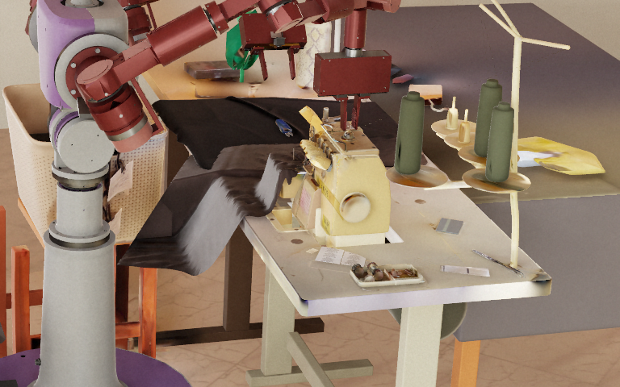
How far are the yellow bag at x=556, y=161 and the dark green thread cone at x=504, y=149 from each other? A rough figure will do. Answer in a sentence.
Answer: The dark green thread cone at x=504, y=149 lies at a distance from the yellow bag at x=556, y=161 of about 0.8 metres.
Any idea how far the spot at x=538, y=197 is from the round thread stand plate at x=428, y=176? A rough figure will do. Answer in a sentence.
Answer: In the real scene, the spot at x=538, y=197 and the round thread stand plate at x=428, y=176 are separated by 0.7 metres, point to point.
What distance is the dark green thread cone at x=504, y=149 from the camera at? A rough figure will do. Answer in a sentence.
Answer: Seen from the camera, the dark green thread cone at x=504, y=149 lies at a depth of 3.5 metres.
